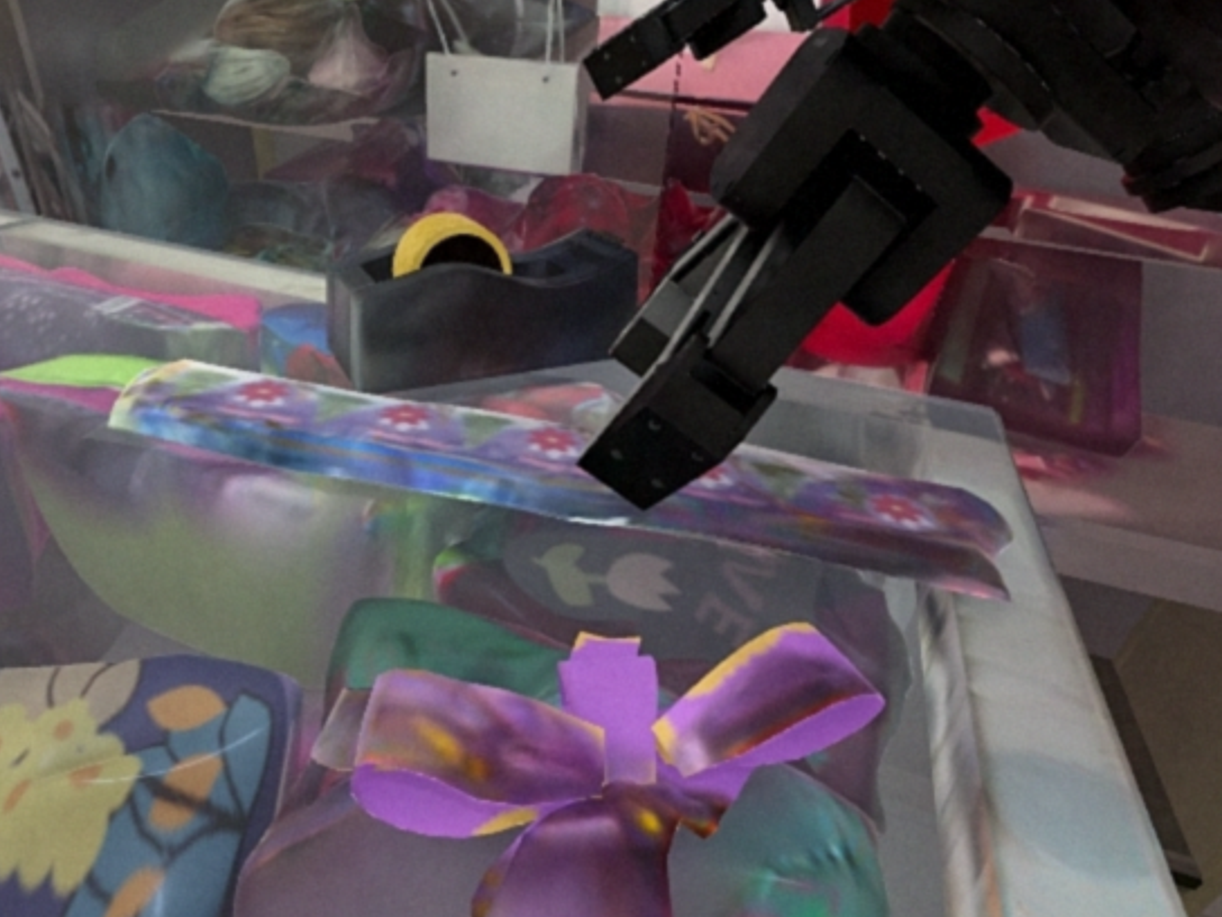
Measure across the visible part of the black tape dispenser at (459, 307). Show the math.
Actual span ≈ 14.7 cm
Edges: (326, 328), (637, 281)
Apparent span = √((637 − 326)² + (328 − 281)²) = 315 px
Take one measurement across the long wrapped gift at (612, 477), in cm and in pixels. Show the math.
Actual span ≈ 32.7 cm
Edges: (123, 391), (1023, 551)
Apparent span = √((1023 − 123)² + (551 − 391)²) = 914 px
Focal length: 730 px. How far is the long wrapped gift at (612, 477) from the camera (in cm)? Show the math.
Depth = focal length × actual span ÷ apparent span = 730 × 32.7 ÷ 914 = 26.1 cm
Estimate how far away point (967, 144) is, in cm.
17.1
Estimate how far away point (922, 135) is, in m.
0.17
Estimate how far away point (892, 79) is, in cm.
16.6
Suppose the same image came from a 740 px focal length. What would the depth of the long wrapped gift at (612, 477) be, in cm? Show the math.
Depth = focal length × actual span ÷ apparent span = 740 × 32.7 ÷ 914 = 26.5 cm
